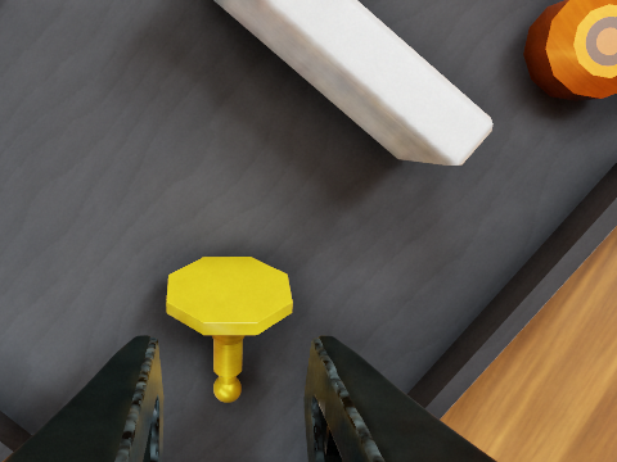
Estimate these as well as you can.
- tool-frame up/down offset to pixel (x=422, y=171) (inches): 1.0 up
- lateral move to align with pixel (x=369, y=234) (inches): 1.1 to the right
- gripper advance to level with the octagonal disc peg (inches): 0.4
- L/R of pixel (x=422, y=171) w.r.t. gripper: right
